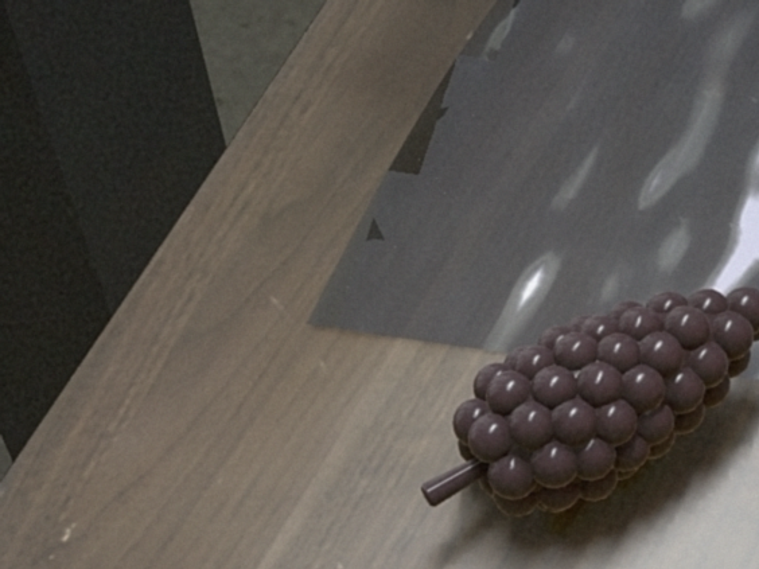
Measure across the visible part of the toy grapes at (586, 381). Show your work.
Real size ≈ 6.0 cm
Opposite edges: (554, 326), (637, 469)
Size in pixels = sqrt((637 - 554)^2 + (469 - 326)^2) = 165 px
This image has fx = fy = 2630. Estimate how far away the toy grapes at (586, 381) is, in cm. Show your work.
Distance = focal length * real size / size in pixels = 2630 * 6.0 / 165 = 95.6 cm
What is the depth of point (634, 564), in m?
0.96
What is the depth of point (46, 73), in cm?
139.0
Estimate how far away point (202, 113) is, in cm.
158.0
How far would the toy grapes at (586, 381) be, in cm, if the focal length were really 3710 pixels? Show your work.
Distance = focal length * real size / size in pixels = 3710 * 6.0 / 165 = 134.9 cm
